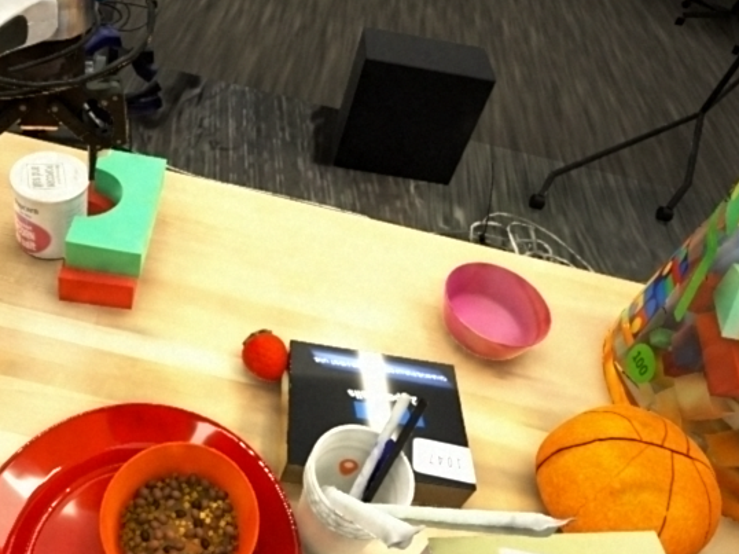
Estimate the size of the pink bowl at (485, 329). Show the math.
Physical size ≈ 11.7 cm
Edges: (445, 288), (544, 338)
Size in pixels = √((544 − 445)² + (338 − 288)²) = 111 px
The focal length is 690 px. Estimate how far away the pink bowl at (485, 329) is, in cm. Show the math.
Distance from the camera = focal length × physical size / size in pixels = 690 × 11.7 / 111 = 72.7 cm
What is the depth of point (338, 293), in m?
0.788
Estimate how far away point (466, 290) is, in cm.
81.8
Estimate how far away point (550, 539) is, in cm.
45.3
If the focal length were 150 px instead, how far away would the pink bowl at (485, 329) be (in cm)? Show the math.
Distance from the camera = focal length × physical size / size in pixels = 150 × 11.7 / 111 = 15.8 cm
